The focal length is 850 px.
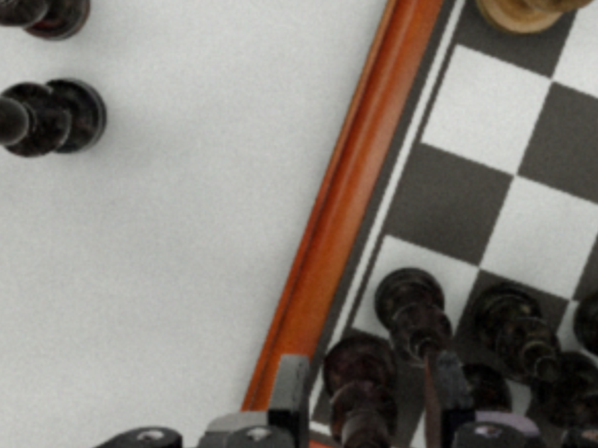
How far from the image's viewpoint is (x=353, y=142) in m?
0.328

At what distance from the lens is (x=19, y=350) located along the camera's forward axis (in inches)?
14.33

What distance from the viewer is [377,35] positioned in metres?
0.326

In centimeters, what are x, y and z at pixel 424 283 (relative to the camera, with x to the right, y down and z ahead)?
(4.8, 2.3, 32.5)

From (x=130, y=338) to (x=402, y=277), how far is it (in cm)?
11.8

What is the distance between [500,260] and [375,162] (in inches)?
2.48

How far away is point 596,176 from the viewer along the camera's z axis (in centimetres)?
32.5

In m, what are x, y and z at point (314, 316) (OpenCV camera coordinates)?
(0.006, 0.036, 0.338)

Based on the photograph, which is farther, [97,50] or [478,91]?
[97,50]

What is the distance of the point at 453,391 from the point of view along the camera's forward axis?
6.73 inches

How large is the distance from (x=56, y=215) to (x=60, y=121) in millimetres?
67

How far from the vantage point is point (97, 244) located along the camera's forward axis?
35.5 centimetres

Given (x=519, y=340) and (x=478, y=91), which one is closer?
(x=519, y=340)

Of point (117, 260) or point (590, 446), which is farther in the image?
point (117, 260)

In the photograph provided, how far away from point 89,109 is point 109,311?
3.31 inches

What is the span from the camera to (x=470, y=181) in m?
0.327

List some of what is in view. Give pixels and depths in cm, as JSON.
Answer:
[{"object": "black pawn", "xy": [517, 314], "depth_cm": 31.8}]

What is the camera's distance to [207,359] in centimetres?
36.2
